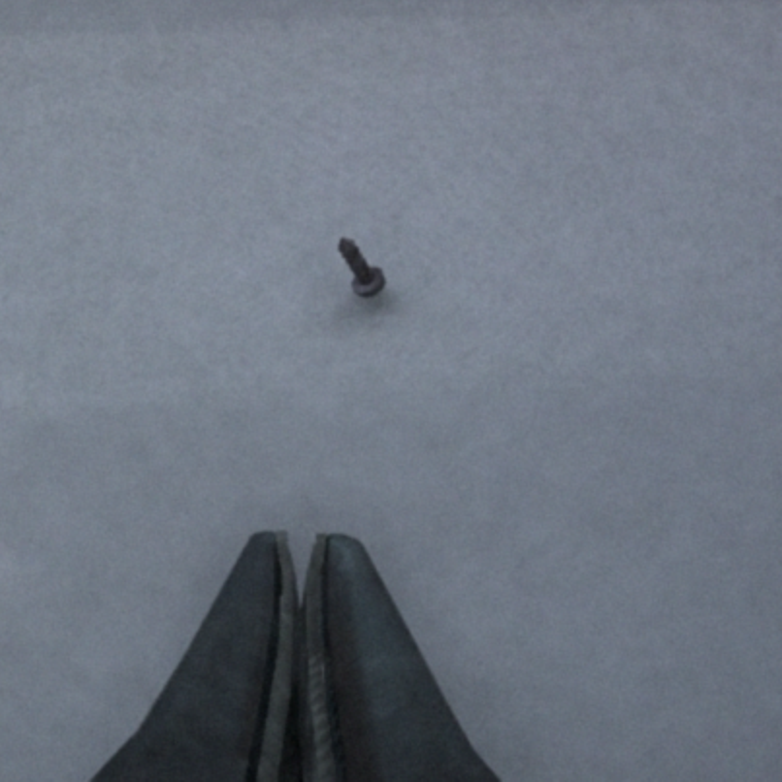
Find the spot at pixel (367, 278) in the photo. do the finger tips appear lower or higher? Lower.
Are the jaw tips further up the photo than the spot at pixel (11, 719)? Yes.
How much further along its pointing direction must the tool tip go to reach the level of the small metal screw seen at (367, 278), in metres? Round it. 0.05 metres.
